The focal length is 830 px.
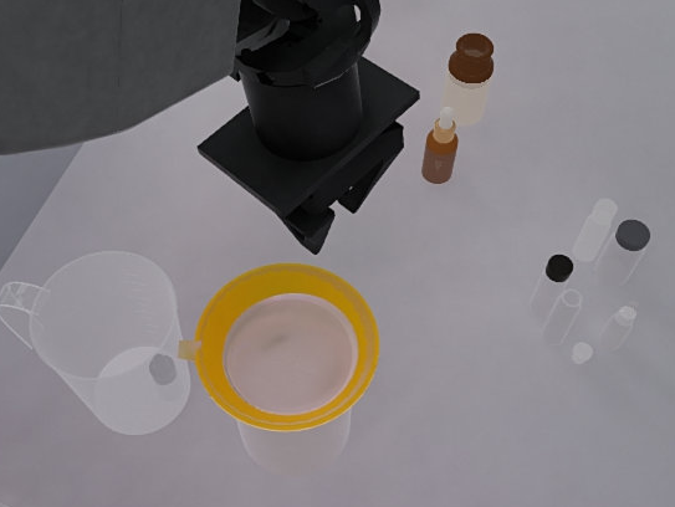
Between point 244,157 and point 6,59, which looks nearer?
point 6,59

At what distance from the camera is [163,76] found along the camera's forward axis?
0.281m

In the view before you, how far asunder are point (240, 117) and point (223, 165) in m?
0.033

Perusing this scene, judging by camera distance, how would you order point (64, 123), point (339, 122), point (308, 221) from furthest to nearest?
point (308, 221)
point (339, 122)
point (64, 123)

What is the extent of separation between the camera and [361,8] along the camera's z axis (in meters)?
0.344

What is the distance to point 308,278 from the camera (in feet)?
1.771

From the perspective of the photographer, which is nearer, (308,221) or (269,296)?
(308,221)

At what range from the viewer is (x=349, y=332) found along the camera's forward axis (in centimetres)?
53.1

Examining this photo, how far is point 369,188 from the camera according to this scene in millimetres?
485

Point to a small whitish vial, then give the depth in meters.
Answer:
(603,218), 0.653 meters

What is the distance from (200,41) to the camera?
0.949 feet

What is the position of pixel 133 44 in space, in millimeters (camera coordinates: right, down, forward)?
(-64, -66, 261)

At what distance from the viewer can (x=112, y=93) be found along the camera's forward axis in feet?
0.872

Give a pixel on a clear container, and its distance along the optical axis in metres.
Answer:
(117, 296), 0.603 metres

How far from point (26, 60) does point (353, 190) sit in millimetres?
283

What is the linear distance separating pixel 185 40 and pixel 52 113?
0.054 meters

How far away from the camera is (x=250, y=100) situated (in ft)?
1.313

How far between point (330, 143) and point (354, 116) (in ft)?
0.062

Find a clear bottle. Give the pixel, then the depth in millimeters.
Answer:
(622, 259), 660 millimeters

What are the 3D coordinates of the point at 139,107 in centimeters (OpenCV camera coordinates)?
(-6.7, -4.9, 27.9)

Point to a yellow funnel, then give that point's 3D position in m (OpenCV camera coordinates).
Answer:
(291, 353), at (-0.029, 0.064, 0.527)
